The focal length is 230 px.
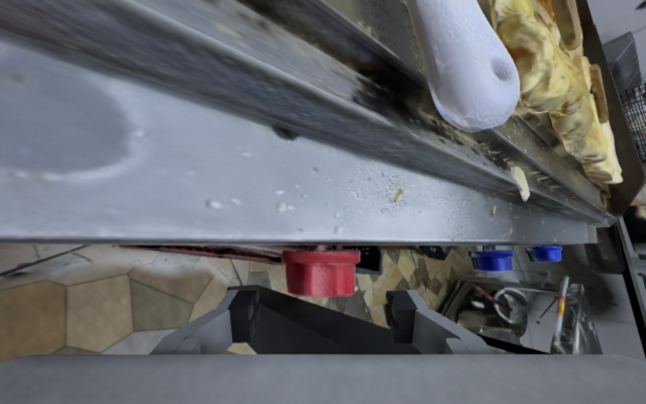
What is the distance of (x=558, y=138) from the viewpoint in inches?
11.29

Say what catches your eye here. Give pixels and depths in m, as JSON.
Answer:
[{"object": "white handled metal scraper", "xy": [458, 66], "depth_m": 0.078}]

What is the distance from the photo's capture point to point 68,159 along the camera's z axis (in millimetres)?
64

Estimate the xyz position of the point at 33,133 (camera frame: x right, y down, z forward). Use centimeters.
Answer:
(-7.8, -1.8, 6.1)

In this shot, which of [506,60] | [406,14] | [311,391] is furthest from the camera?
[406,14]

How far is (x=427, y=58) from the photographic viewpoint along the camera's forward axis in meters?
0.085

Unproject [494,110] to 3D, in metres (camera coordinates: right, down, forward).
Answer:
(0.061, -0.033, 0.081)

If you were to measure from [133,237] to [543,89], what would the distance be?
27.5 cm

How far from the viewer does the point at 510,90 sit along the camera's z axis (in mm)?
81

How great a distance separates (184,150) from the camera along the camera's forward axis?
80 millimetres

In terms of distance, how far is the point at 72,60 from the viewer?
6.6 centimetres

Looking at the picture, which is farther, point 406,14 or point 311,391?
point 406,14

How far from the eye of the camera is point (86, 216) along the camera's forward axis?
6.5 centimetres

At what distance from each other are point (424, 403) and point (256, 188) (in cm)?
8.5

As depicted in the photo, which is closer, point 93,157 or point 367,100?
point 93,157

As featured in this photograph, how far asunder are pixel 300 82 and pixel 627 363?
128 millimetres

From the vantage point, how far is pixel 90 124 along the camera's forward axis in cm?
6.7

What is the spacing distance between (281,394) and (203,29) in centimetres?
9.6
